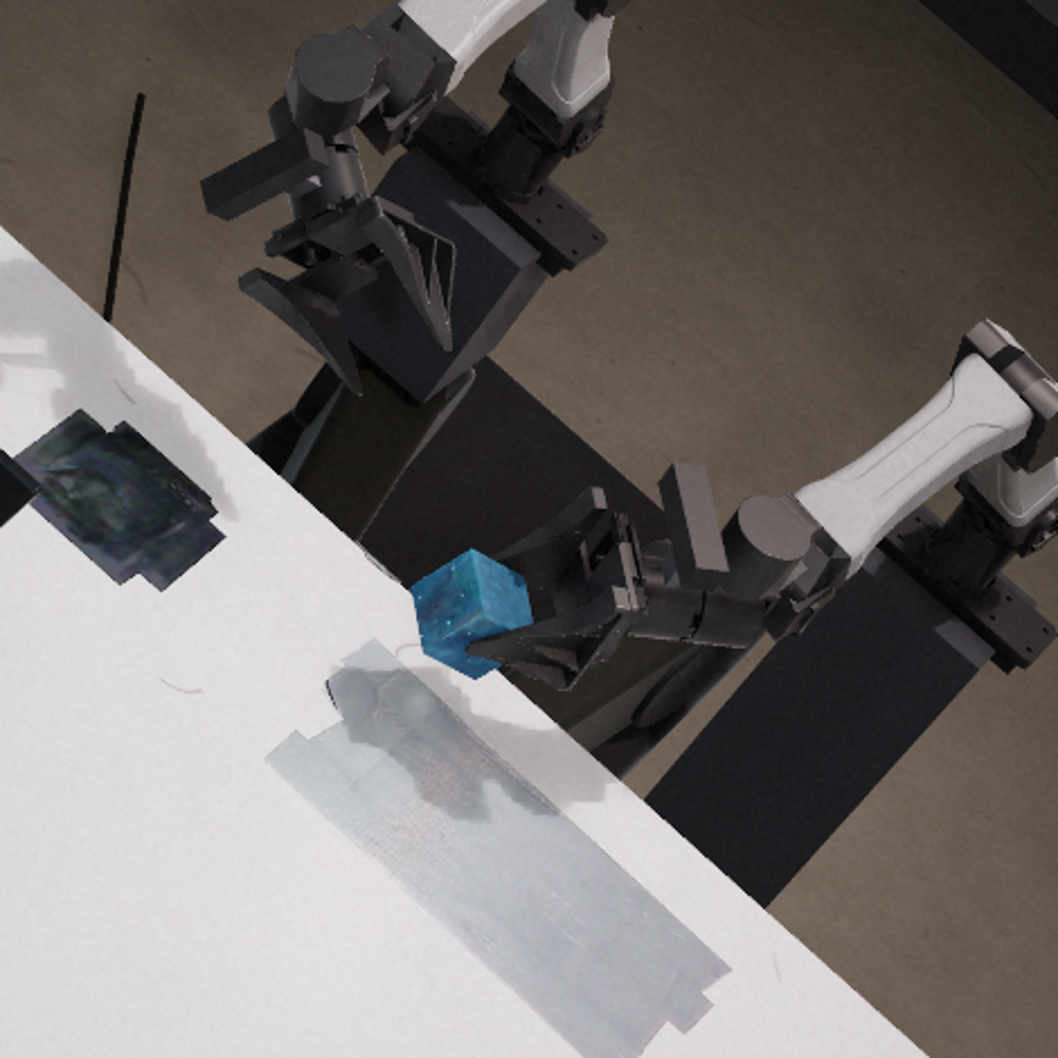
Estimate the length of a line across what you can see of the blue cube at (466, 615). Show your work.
True span ≈ 8.0 cm
Edges: (441, 662), (495, 562)
Span in the image = sqrt((495 - 441)^2 + (662 - 562)^2) = 114 px
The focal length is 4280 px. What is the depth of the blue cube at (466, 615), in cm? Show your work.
Depth = focal length * true span / span in the image = 4280 * 8.0 / 114 = 300.4 cm
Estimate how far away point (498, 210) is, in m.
3.58
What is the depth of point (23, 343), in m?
3.13
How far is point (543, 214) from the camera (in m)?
3.59
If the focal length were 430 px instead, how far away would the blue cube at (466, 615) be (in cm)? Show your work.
Depth = focal length * true span / span in the image = 430 * 8.0 / 114 = 30.2 cm
